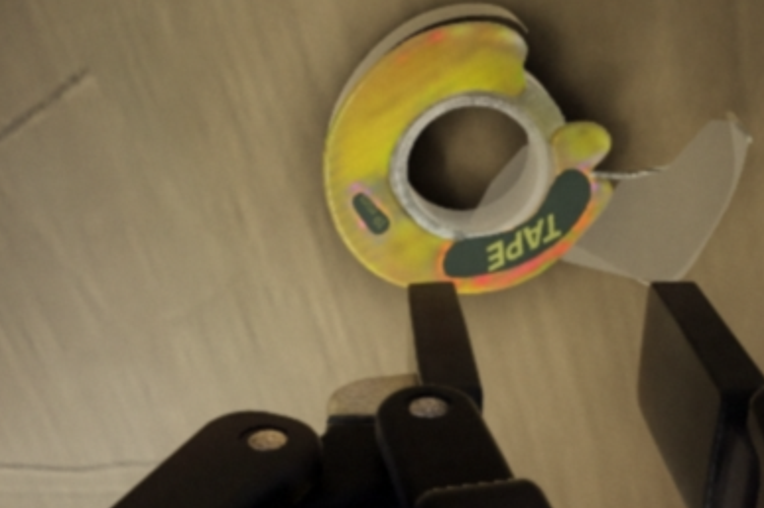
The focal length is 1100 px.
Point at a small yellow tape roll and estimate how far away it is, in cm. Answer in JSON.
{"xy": [656, 217], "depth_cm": 21.1}
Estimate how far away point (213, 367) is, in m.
0.239
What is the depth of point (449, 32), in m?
0.196
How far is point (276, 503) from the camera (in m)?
0.113
